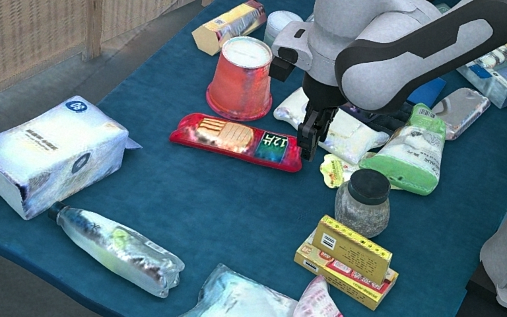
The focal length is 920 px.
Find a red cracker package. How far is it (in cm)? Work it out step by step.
Pixel: (197, 134)
Edges: (234, 157), (242, 124)
Size in pixels = sqrt((242 - 234)**2 + (157 - 124)**2) = 34 px
True size ~ 5.8 cm
Depth = focal length * true size / size in pixels = 920 * 5.8 / 34 = 156.9 cm
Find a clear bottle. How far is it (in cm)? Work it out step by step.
Pixel: (94, 234)
Edges: (58, 212), (178, 283)
Size in pixels = sqrt((178 - 58)**2 + (283 - 212)**2) = 139 px
True size ~ 21.0 cm
Depth = focal length * true size / size in pixels = 920 * 21.0 / 139 = 139.0 cm
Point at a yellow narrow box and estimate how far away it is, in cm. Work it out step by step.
Pixel: (331, 236)
Edges: (316, 228), (387, 270)
Size in pixels = sqrt((387 - 316)**2 + (270 - 228)**2) = 82 px
True size ~ 12.4 cm
Depth = focal length * true size / size in pixels = 920 * 12.4 / 82 = 139.1 cm
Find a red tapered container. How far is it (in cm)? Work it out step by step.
Pixel: (236, 84)
Edges: (238, 120), (239, 36)
Size in pixels = sqrt((239 - 238)**2 + (120 - 36)**2) = 84 px
True size ~ 15.0 cm
Depth = focal length * true size / size in pixels = 920 * 15.0 / 84 = 164.3 cm
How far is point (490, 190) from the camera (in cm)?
161.5
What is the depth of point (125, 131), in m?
1.448
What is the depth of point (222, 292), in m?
1.339
